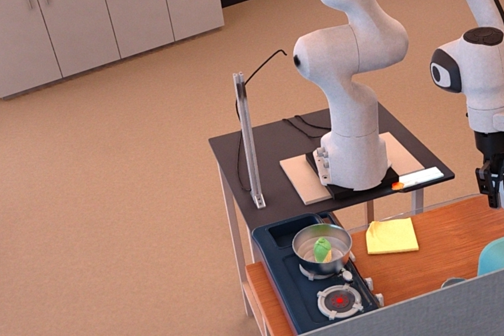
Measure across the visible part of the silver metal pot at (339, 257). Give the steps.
Actual span ≈ 11.4 cm
Edges: (293, 249), (350, 249)
Span in pixels = 350 − 293 = 57 px
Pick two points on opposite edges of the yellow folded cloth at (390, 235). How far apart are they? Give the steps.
Actual span ≈ 10.6 cm
Edges: (366, 239), (414, 233)
Span in pixels = √((414 − 366)² + (239 − 233)²) = 48 px
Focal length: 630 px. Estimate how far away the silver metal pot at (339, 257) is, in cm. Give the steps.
Depth = focal length × actual span / span in pixels = 630 × 11.4 / 57 = 126.0 cm
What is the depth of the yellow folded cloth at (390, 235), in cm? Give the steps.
Depth = focal length × actual span / span in pixels = 630 × 10.6 / 48 = 139.1 cm
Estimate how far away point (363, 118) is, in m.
1.422
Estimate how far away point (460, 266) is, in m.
1.284
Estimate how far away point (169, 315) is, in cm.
225.1
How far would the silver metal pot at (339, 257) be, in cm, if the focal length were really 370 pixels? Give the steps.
Depth = focal length × actual span / span in pixels = 370 × 11.4 / 57 = 74.0 cm
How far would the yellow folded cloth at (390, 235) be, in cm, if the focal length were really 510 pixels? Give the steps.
Depth = focal length × actual span / span in pixels = 510 × 10.6 / 48 = 112.6 cm
